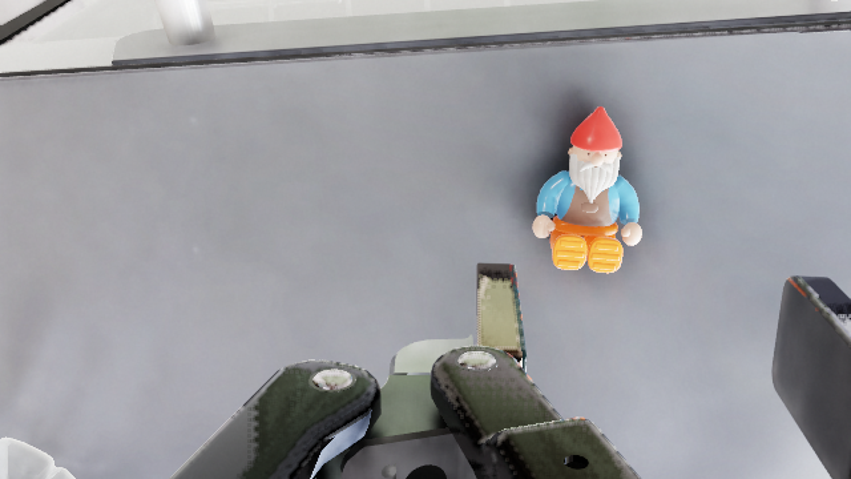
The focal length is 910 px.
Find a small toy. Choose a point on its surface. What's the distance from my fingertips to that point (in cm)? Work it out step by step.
Where the fingertips would meet: pixel (640, 313), depth ≈ 16.6 cm
Small toy: pixel (596, 188), depth ≈ 20.8 cm
Forward = object depth - fingertip depth = 20.8 - 16.6 = 4.2 cm
Right of the fingertips ≈ 0.0 cm
Down from the fingertips ≈ -2.5 cm
Distance = sqrt(forward^2 + right^2 + down^2) = sqrt(4.2^2 + 0.0^2 + (-2.5)^2) = 4.9 cm
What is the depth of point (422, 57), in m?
0.211
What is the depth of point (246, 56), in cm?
21.5
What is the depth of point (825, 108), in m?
0.209
